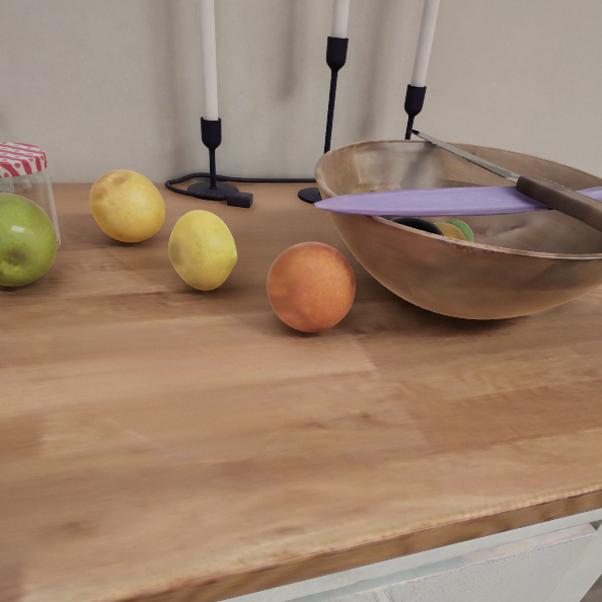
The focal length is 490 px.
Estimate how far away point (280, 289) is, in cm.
40.4
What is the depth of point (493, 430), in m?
0.360
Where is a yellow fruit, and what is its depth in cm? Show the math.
Position in the image: (135, 200)
Opposite edges: (102, 229), (150, 181)
Apparent size = √((150 − 102)² + (229 − 181)²) = 68 px
Physical size ≈ 7.6 cm
Depth = focal length × physical size ÷ apparent size = 490 × 7.6 ÷ 68 = 54.8 cm
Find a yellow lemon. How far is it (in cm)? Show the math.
Position in the image: (208, 256)
Opposite edges: (176, 224), (227, 275)
Apparent size = √((227 − 176)² + (275 − 224)²) = 72 px
Physical size ≈ 6.7 cm
Depth = focal length × physical size ÷ apparent size = 490 × 6.7 ÷ 72 = 45.6 cm
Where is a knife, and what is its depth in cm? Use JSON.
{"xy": [583, 212], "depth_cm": 37.5}
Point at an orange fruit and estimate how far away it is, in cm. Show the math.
Position in the image: (302, 301)
Opposite edges: (279, 254), (343, 318)
Apparent size = √((343 − 279)² + (318 − 254)²) = 91 px
Physical size ≈ 7.6 cm
Depth = focal length × physical size ÷ apparent size = 490 × 7.6 ÷ 91 = 40.9 cm
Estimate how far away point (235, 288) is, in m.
0.502
